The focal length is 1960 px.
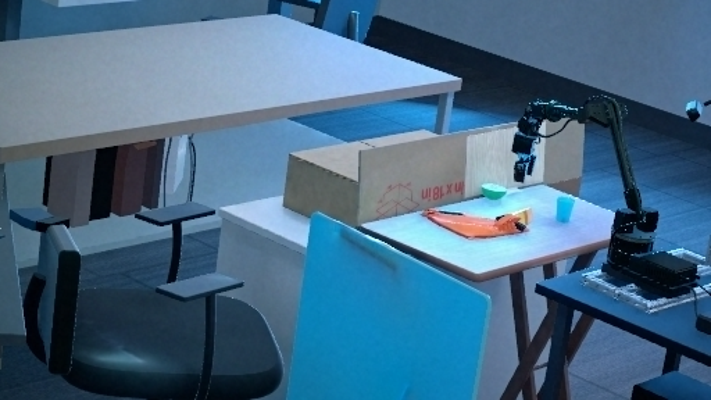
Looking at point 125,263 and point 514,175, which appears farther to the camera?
point 125,263

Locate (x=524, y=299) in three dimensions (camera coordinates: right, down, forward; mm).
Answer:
(402, 237, 4674)

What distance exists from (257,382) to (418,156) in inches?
27.05

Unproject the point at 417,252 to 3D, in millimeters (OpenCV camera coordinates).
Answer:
(133, 112, 4221)

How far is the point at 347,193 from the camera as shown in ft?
15.016

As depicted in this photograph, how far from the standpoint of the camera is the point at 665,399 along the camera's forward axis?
437.9cm

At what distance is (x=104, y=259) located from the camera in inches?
240.40

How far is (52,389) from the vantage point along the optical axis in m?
5.136

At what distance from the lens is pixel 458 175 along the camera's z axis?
15.004 ft

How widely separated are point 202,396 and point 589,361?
6.802ft

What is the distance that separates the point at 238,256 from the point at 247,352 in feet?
1.575

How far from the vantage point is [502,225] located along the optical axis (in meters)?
4.389

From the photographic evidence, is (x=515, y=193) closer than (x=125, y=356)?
No

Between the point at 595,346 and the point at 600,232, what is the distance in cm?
150.3

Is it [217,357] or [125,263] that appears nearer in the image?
[217,357]

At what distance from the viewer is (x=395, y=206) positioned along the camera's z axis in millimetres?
4420

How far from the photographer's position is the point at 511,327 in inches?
193.61
